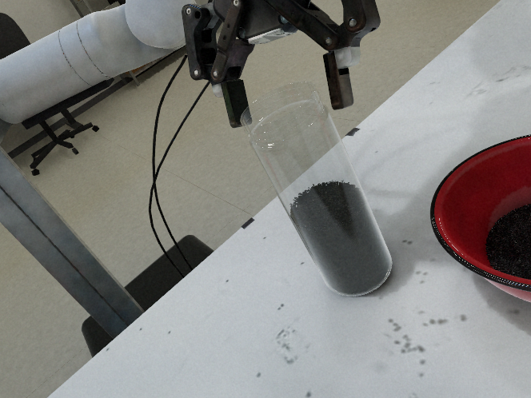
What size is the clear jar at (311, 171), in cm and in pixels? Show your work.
Physical size ~ 18.8 cm
Edges: (271, 90), (371, 291)
Size in the image = sqrt((371 - 271)**2 + (291 - 90)**2) = 225 px
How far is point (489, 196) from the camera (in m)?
0.36
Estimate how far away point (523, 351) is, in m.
0.28
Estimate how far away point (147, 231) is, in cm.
181.1
